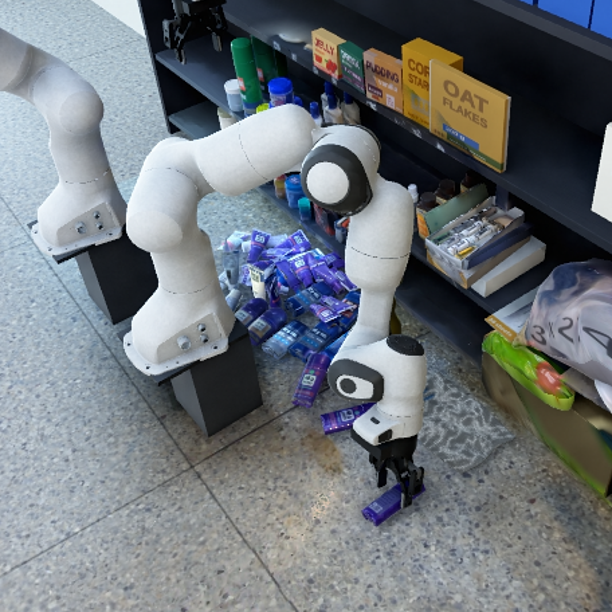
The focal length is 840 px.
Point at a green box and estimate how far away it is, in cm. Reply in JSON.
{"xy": [354, 55], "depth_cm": 171.6}
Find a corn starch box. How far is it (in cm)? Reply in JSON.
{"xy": [411, 78], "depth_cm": 161.6}
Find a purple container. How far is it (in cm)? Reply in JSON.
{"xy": [383, 505], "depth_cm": 163.7}
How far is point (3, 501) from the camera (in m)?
1.713
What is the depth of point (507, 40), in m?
1.687
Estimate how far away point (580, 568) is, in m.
1.557
